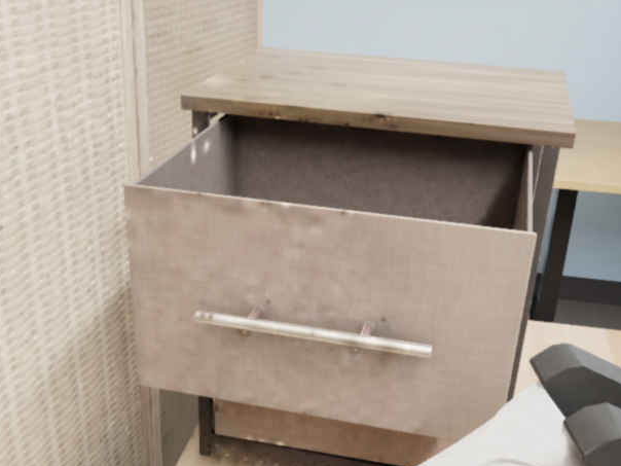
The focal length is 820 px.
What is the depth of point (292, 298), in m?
0.69
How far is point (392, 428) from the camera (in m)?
0.72
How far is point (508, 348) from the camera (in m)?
0.66
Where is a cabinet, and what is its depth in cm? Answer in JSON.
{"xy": [410, 198], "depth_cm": 91.2}
